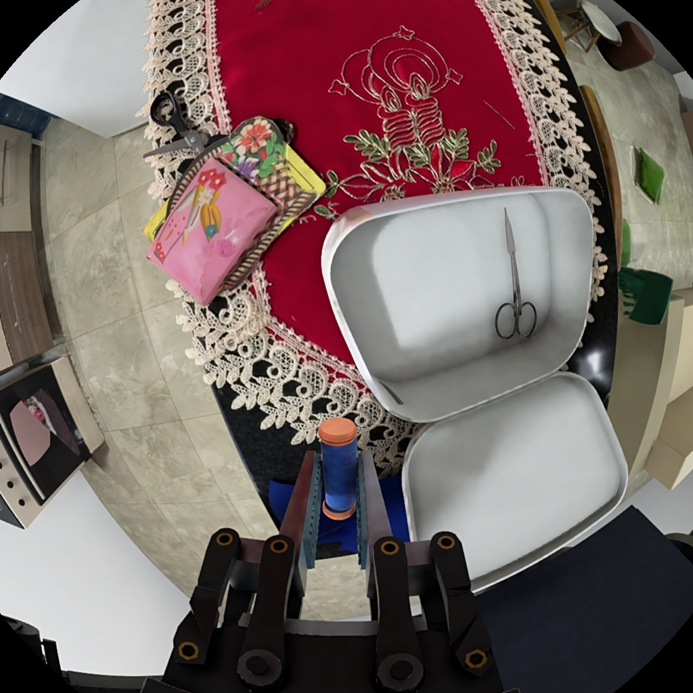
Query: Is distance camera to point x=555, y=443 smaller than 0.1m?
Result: Nope
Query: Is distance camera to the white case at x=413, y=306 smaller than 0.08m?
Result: Nope
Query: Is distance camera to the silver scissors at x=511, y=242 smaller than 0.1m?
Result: Nope
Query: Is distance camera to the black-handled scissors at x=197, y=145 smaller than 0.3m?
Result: Yep
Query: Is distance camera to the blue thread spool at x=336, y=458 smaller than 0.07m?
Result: Nope
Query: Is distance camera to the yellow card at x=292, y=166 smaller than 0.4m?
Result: Yep
